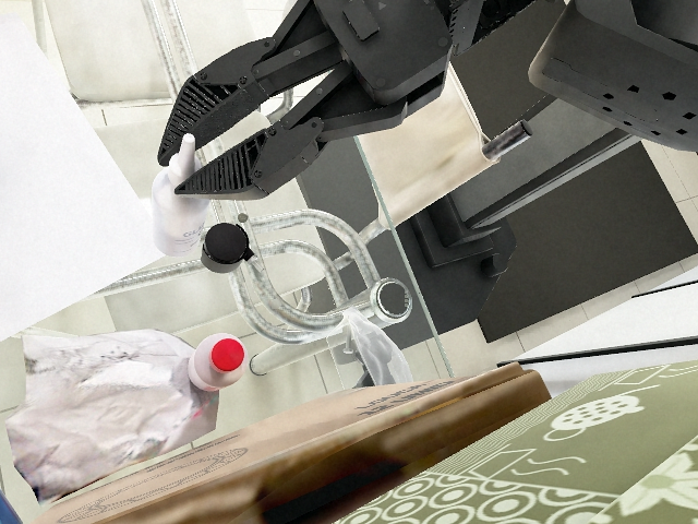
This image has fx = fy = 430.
Query: closer to camera: the crumpled white papers at (75, 407) or the spot at (395, 81)?
Result: the spot at (395, 81)
Query: The spot at (454, 448) or the black caster wheel at (226, 245), farther from camera?
Result: the black caster wheel at (226, 245)
Query: what depth is the spot at (27, 76) at
In cm, please.
Result: 40.4cm
Query: Report the depth value at the spot at (529, 226). In cm, please.
Result: 176.6cm
